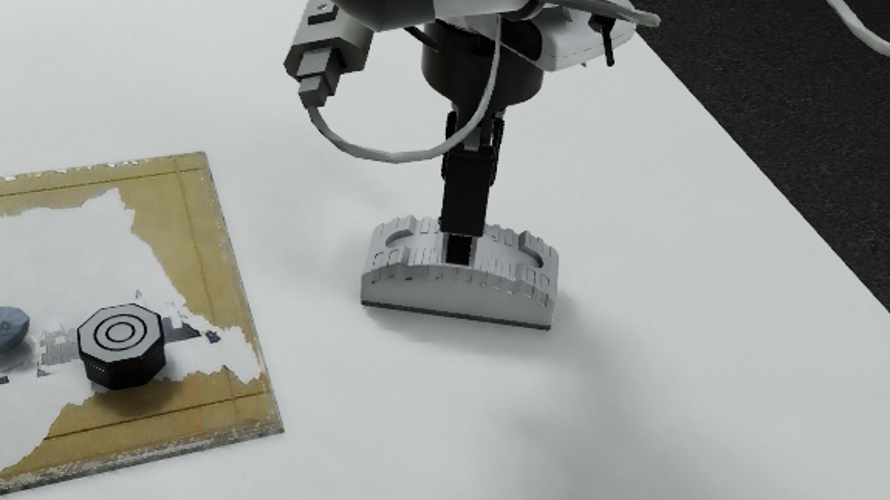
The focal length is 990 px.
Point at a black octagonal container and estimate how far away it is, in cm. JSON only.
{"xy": [133, 353], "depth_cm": 61.5}
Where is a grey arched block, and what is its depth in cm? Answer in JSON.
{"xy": [502, 267], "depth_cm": 69.1}
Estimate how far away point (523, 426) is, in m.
0.649
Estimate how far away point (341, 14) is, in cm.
52.5
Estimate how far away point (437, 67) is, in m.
0.574
